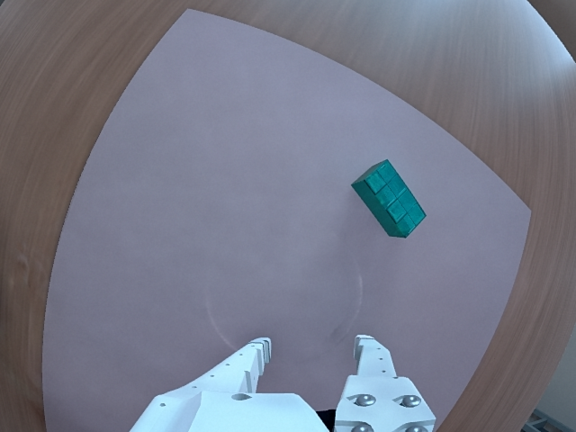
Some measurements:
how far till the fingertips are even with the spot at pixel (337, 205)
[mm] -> roughly 30mm
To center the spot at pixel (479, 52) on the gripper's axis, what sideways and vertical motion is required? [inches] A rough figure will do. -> right: 7in and up: 9in
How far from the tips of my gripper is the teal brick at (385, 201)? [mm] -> roughly 86mm
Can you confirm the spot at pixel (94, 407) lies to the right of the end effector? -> no
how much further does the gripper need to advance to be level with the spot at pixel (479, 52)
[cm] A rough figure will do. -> roughly 5cm
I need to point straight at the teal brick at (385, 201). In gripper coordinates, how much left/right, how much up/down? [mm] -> right: 47mm and up: 71mm
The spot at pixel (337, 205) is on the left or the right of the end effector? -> right
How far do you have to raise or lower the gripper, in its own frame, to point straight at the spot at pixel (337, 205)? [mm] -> up: 69mm
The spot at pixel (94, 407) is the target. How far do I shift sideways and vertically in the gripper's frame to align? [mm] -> left: 160mm and down: 91mm
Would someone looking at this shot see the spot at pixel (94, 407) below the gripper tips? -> yes
